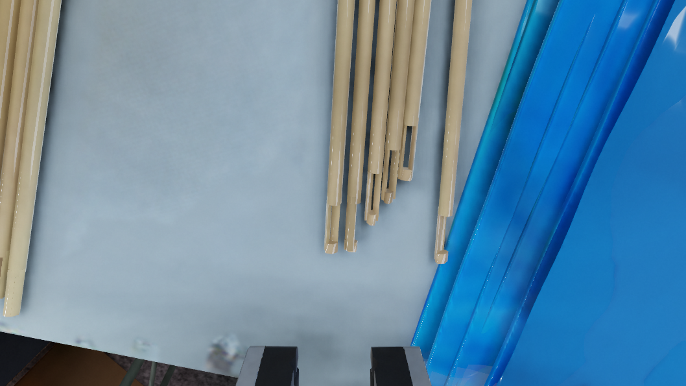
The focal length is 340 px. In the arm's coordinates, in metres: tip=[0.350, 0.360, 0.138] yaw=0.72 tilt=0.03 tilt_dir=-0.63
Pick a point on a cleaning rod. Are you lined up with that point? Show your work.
Cleaning rod: at (2, 100)
Going straight down, the gripper lands at: (335, 274)
Error right in the image ≈ -0.121 m
Error up in the image ≈ 0.077 m
Image right, in the arm's axes = (cos(yaw), sin(yaw)) = (cos(0.72), sin(0.72)) = (0.752, 0.659)
Image up, in the arm's axes = (-sin(yaw), cos(yaw)) = (-0.659, 0.752)
Move = error right × image right + error up × image up = -0.121 × (0.752, 0.659) + 0.077 × (-0.659, 0.752) = (-0.142, -0.022) m
Target = tip + move = (0.350, 0.360) + (-0.142, -0.022) = (0.208, 0.338) m
Length of the move = √((-0.142)² + (-0.022)²) = 0.144 m
Lined up (within 0.02 m)? 0.144 ≥ 0.02, so no
